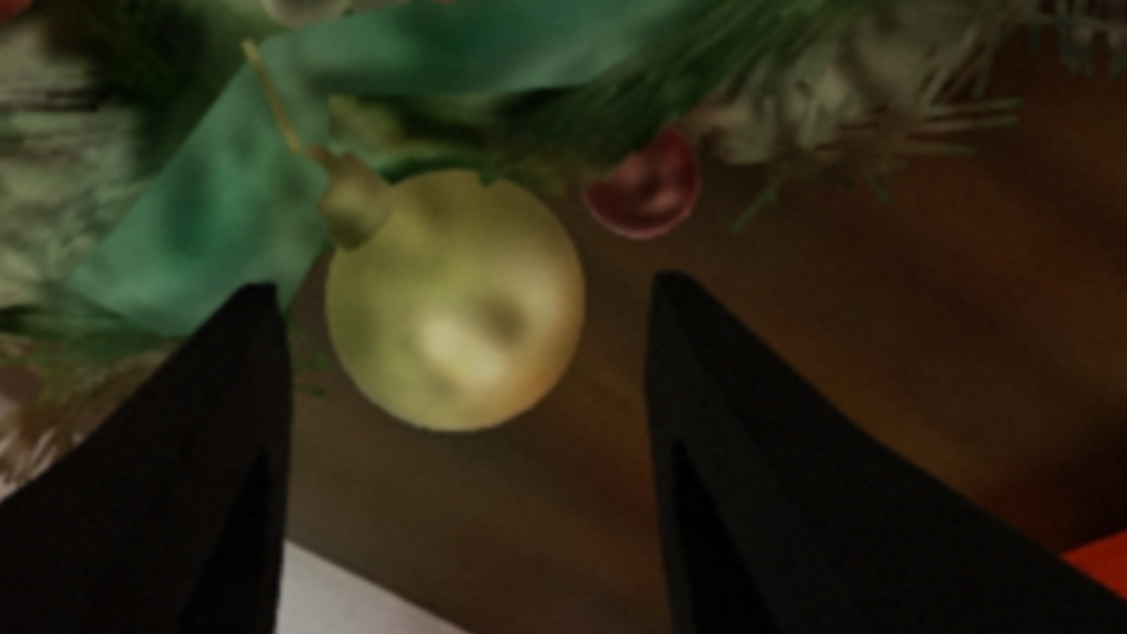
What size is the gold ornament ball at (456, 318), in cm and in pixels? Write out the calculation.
Actual size ≈ 2.3 cm
Endpoints: (438, 171), (471, 430)
Apparent size = √((471 − 438)² + (430 − 171)²) = 261 px
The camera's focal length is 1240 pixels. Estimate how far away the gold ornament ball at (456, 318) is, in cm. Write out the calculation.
Depth = focal length × actual size / apparent size = 1240 × 2.3 / 261 = 10.9 cm
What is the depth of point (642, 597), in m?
0.278
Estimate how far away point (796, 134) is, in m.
0.132
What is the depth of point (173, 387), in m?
0.085
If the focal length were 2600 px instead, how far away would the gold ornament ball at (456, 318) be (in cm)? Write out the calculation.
Depth = focal length × actual size / apparent size = 2600 × 2.3 / 261 = 22.9 cm
